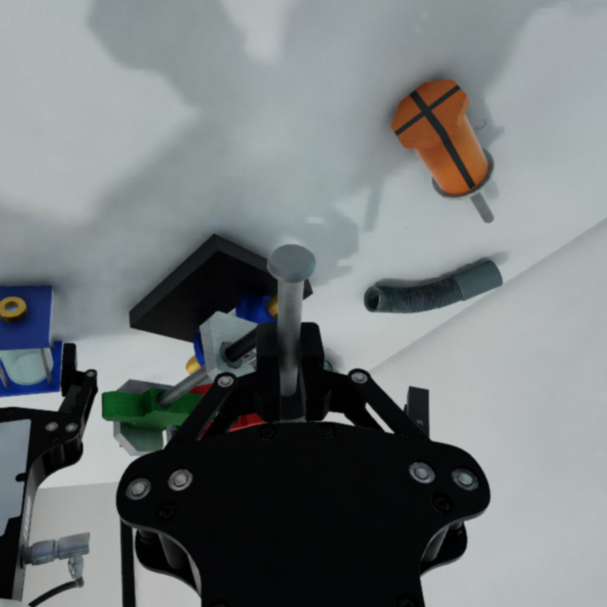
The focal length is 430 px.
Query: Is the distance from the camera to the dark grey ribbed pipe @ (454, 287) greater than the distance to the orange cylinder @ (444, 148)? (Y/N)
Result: Y
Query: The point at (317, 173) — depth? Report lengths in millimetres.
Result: Roughly 283 mm from the viewpoint.
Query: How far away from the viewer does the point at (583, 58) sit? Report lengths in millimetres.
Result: I'd estimate 268 mm.
